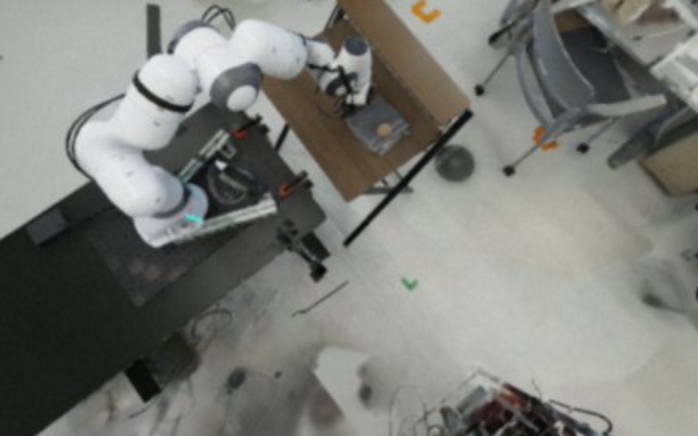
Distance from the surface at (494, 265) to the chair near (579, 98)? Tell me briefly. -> Somewhere around 0.93 m.
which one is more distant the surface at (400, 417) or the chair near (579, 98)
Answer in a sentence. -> The surface at (400, 417) is further.
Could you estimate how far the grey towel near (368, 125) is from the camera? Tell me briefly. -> 1.40 m.
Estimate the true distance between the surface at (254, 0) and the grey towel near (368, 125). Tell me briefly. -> About 1.54 m.
